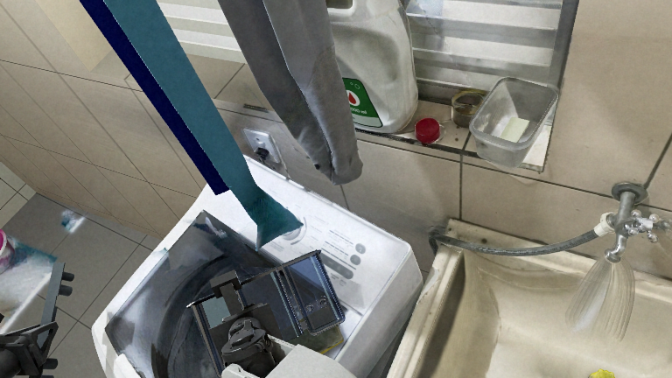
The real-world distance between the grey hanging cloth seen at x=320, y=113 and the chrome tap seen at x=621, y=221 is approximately 20 inches.
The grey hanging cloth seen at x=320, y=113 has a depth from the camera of 30 inches.
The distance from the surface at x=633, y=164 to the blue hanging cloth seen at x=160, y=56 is 28 inches.
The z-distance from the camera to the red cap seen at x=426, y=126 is 38 inches.
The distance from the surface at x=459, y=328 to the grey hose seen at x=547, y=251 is 14 inches.
